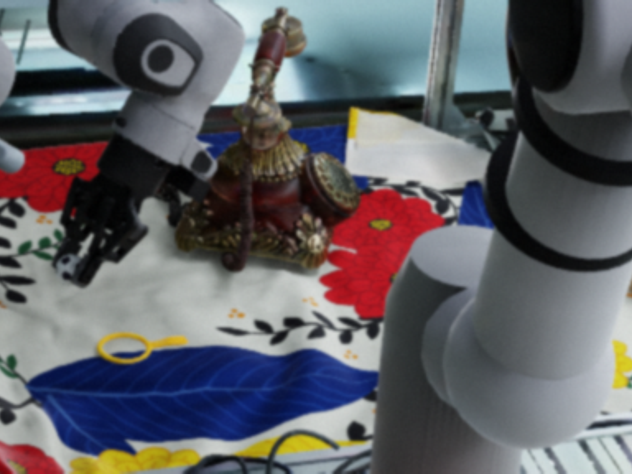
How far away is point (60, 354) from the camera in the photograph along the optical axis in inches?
95.49

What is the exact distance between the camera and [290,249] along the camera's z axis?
102.18 inches

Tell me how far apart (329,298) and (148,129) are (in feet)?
1.06

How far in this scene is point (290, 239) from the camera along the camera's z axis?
2.59 m

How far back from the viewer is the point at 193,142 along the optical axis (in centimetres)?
243.4

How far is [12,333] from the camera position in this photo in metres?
2.45

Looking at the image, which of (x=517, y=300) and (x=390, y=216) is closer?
(x=517, y=300)

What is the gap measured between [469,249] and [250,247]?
2.813 ft

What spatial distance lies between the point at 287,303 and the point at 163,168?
0.23 metres

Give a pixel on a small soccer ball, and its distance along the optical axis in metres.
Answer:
(66, 270), 2.441 metres

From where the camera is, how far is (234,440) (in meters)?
2.30

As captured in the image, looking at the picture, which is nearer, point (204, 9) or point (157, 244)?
point (204, 9)

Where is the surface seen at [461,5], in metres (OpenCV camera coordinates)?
(0.193, -0.306, 2.864)

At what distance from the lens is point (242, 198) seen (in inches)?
98.52

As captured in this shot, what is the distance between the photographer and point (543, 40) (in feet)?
4.64

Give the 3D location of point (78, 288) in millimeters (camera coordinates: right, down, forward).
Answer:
(-280, 61, 2548)

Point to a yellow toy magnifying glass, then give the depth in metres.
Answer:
[127, 334], 2.463 metres

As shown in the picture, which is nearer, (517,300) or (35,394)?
(517,300)

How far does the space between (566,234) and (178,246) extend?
1132mm
